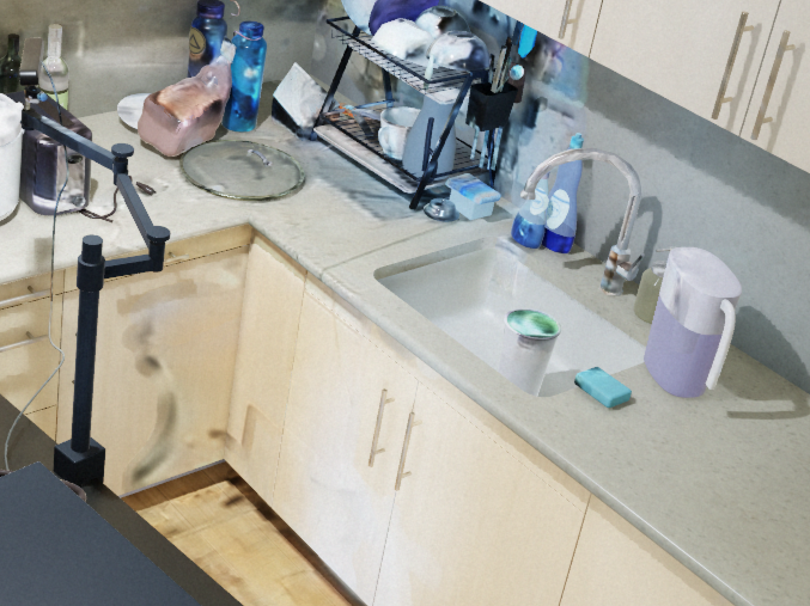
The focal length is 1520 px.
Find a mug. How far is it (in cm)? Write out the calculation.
Pixel: (399, 118)
Edges: (385, 153), (402, 106)
Size in the image = sqrt((402 - 385)^2 + (153 - 106)^2) = 50 px
Physical size ≈ 12.8 cm
Distance = focal length * physical size / size in the image = 1520 * 12.8 / 50 = 389.1 cm
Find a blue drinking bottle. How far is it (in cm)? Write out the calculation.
Pixel: (254, 44)
Edges: (238, 132), (251, 21)
Size in the image = sqrt((251 - 238)^2 + (132 - 21)^2) = 112 px
Physical size ≈ 28.6 cm
Distance = focal length * physical size / size in the image = 1520 * 28.6 / 112 = 388.1 cm
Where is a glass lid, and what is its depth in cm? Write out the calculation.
Pixel: (242, 172)
Edges: (180, 170), (303, 170)
Size in the image = 303 - 180 = 123 px
Physical size ≈ 30.4 cm
Distance = focal length * physical size / size in the image = 1520 * 30.4 / 123 = 375.7 cm
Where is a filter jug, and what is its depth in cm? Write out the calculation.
Pixel: (686, 287)
Edges: (675, 395), (711, 253)
Size in the image = sqrt((711 - 675)^2 + (395 - 253)^2) = 146 px
Physical size ≈ 29.4 cm
Distance = focal length * physical size / size in the image = 1520 * 29.4 / 146 = 306.1 cm
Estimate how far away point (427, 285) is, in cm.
352.6
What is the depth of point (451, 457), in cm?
318.0
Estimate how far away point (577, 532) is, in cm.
291.5
